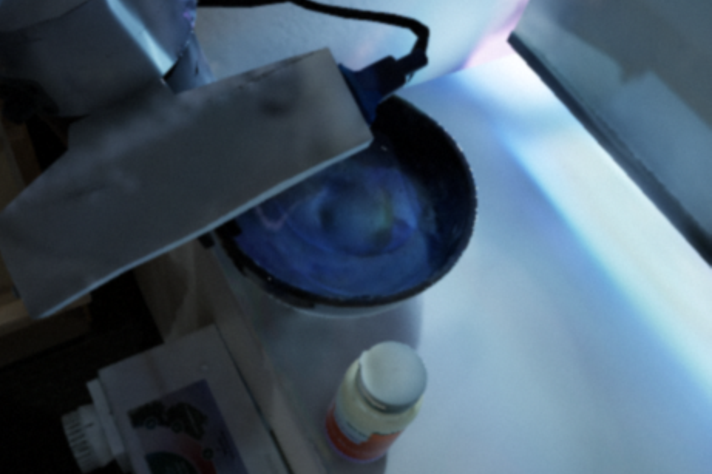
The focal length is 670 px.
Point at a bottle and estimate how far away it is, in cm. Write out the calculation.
Pixel: (365, 436)
Endpoints: (343, 380), (409, 424)
Size in the image = √((409 - 343)² + (424 - 380)²) = 79 px
True size ≈ 4.6 cm
Distance from the camera = focal length × true size / size in the image = 670 × 4.6 / 79 = 39.0 cm
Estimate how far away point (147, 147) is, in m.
0.230
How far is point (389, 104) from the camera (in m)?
0.502
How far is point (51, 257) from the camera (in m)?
0.225
